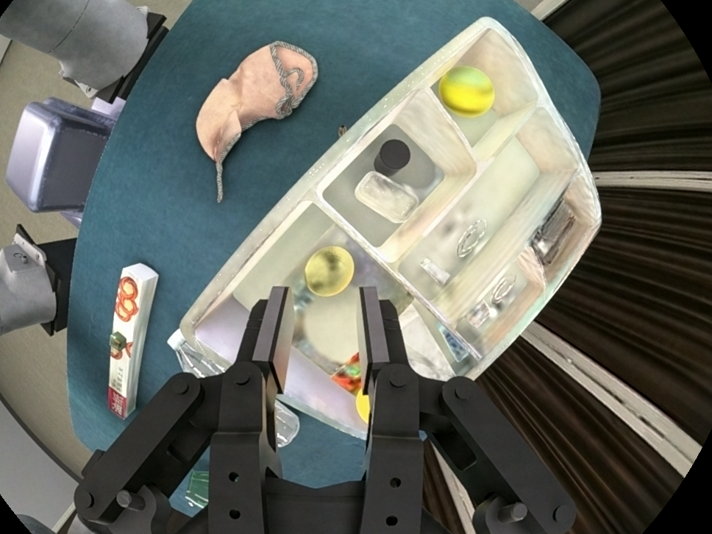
What's the approach-axis offset to the surface at (370,57) from the fingertips (centimetres)? Roughly is fine. Answer in a sentence.
Along the tool axis, the surface at (370,57) sits beyond the tool tip by 32 cm.
To center the gripper on the yellow ball at (454,85), go left or right? Answer in a sentence.
With respect to the fingers, the yellow ball at (454,85) is located on the right.
Sideways move to line up with the pink cloth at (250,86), please. In centimetres, please. Roughly is fine. Answer in a sentence.
The sideways correction needed to align the end effector with the pink cloth is 10 cm left.
Sideways move to line up with the translucent rounded rectangular block at (404,207), please. In centimetres, please. Roughly is fine. Answer in a sentence.
Centering the tool tip on the translucent rounded rectangular block at (404,207) calls for a sideways translation of 4 cm right.
In image terms, is the surface at (401,65) left of the end effector? Write 1 for yes and 0 for no.
0
